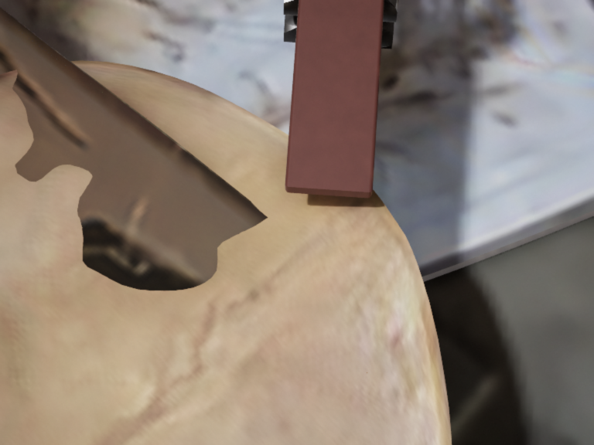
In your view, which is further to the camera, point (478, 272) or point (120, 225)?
point (478, 272)

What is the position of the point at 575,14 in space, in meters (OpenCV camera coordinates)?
(0.092, -0.069, 0.527)

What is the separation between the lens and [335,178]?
1.255ft

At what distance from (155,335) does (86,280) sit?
0.078 ft

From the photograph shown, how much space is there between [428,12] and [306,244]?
0.511 feet

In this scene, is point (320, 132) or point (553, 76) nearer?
point (320, 132)

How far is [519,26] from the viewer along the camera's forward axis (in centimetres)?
52.5

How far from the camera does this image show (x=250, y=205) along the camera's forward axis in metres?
0.405

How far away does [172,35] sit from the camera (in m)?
0.521

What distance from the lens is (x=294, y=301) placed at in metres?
0.389

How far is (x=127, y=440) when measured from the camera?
37.8 cm

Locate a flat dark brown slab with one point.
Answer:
[164,223]

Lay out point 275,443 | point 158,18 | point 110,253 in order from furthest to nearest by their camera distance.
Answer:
point 158,18
point 110,253
point 275,443

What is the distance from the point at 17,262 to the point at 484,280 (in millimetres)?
163

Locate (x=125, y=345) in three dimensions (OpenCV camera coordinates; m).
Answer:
(-0.042, 0.030, 0.386)

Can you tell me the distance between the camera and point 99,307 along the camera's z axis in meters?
0.391

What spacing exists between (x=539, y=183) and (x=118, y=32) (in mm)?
146

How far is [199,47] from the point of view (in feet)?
1.704
